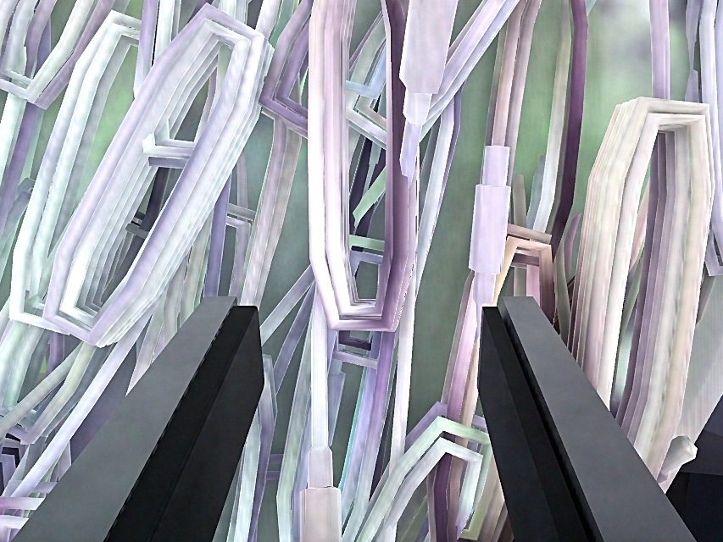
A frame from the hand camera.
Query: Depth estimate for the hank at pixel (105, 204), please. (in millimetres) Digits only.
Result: 125
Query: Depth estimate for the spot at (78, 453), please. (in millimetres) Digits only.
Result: 160
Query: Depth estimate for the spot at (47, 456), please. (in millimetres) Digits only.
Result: 139
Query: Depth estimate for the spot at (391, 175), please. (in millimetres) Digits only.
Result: 115
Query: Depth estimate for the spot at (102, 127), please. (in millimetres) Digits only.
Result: 158
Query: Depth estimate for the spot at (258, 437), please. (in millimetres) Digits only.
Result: 129
